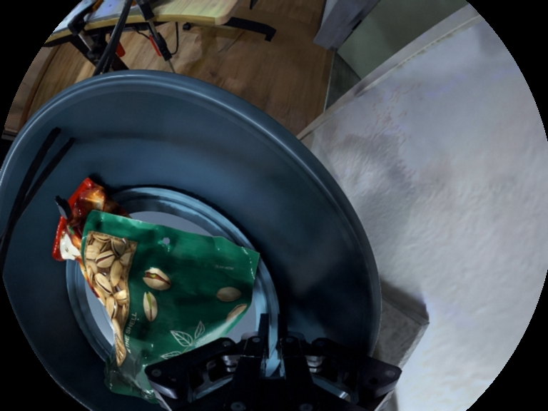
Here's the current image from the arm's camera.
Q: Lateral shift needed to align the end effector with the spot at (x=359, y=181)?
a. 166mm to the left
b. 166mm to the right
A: b. 166mm to the right
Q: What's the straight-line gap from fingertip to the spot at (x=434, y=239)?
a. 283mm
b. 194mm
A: b. 194mm
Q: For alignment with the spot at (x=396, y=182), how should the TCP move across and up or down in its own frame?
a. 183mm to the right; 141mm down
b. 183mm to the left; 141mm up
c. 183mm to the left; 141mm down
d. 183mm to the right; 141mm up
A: d. 183mm to the right; 141mm up
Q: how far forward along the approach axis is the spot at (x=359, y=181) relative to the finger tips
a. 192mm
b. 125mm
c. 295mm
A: a. 192mm
